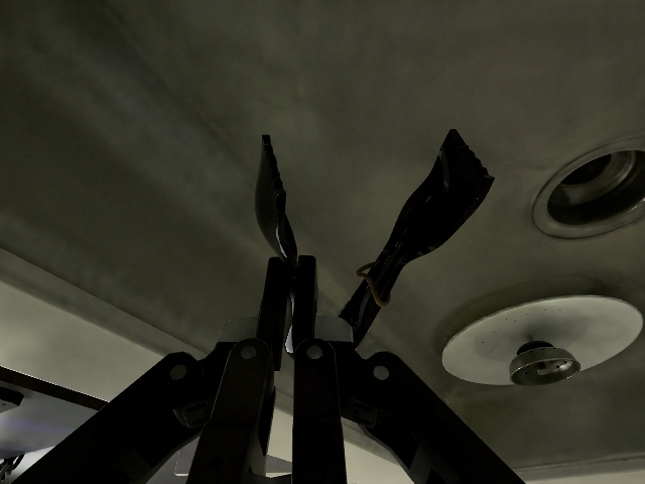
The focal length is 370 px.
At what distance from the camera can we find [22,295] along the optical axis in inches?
6.87

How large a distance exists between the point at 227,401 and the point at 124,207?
17.6 cm

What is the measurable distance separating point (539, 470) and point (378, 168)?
1.691 ft

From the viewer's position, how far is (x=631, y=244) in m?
0.371

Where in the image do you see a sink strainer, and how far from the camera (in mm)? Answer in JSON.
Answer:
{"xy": [526, 357], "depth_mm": 443}

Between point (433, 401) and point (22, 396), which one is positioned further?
point (22, 396)

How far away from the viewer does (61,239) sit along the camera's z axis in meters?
0.188

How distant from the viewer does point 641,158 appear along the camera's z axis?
33.1 cm

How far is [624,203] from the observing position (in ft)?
1.150

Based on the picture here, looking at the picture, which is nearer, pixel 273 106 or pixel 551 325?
pixel 273 106

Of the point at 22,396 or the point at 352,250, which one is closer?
the point at 352,250

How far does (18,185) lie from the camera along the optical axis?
0.591ft

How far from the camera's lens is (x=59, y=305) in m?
0.182

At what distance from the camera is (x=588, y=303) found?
16.38 inches

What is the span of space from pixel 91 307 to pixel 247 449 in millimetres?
151

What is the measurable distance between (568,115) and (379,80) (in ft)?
0.463

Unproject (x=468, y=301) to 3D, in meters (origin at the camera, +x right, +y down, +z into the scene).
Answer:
(0.171, 0.071, 0.440)

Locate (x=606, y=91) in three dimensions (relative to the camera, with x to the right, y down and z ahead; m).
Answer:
(0.191, -0.102, 0.252)
